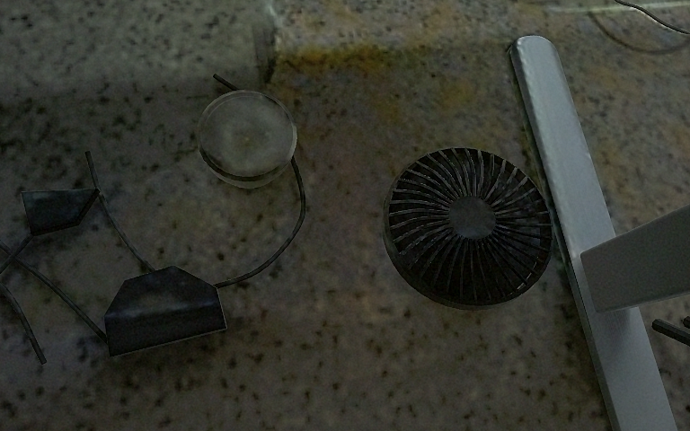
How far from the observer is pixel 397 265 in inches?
28.32

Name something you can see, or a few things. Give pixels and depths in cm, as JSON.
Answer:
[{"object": "floor fan", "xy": [491, 238], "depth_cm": 72.1}, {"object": "translucent round disc", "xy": [239, 144], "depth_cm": 74.1}]

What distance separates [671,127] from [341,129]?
0.483 metres

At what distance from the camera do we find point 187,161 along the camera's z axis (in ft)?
2.622

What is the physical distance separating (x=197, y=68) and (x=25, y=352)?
41.3 centimetres

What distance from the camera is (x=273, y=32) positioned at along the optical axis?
34.08 inches

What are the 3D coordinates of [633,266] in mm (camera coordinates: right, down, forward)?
(318, 56, 681)

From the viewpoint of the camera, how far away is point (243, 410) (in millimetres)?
723

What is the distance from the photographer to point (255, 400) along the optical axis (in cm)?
72.8

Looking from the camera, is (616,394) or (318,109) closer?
(616,394)

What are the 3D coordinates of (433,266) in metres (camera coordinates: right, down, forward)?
(0.106, 0.061, 0.742)

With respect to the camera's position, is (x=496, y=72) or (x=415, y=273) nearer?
(x=415, y=273)

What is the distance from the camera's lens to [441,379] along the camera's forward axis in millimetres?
760

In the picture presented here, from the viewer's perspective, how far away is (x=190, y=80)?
2.725 feet

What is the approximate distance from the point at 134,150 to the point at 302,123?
22.0 cm

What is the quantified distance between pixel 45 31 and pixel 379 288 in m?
0.559

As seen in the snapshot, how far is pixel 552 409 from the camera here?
0.766 metres

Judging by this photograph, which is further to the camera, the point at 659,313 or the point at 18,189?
the point at 659,313
